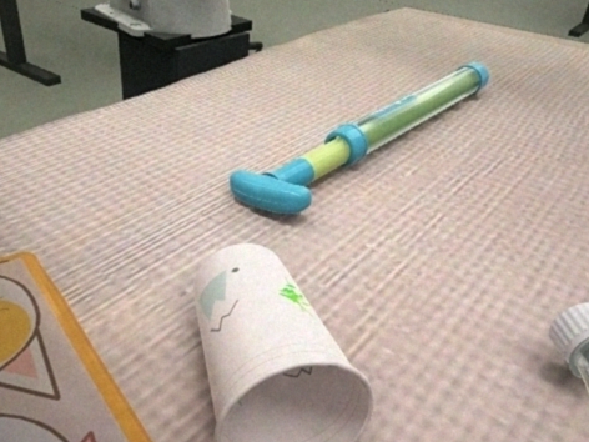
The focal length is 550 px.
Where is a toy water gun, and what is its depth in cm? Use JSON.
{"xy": [409, 110], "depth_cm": 52.4}
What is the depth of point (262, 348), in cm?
21.9
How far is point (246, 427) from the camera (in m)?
0.254
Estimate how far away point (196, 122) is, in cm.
54.6
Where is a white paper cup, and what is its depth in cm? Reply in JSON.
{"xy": [281, 366], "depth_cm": 20.6}
